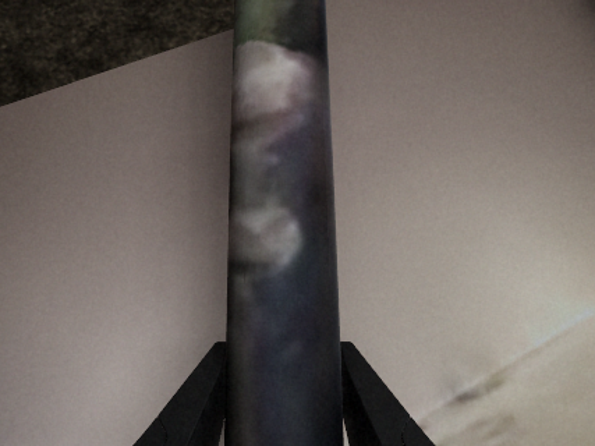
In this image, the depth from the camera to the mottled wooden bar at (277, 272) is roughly 114 millimeters.
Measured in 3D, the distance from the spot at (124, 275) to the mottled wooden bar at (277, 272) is 93 millimeters.
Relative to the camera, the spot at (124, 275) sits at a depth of 173 millimeters.
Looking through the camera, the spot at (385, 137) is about 197 millimeters away.
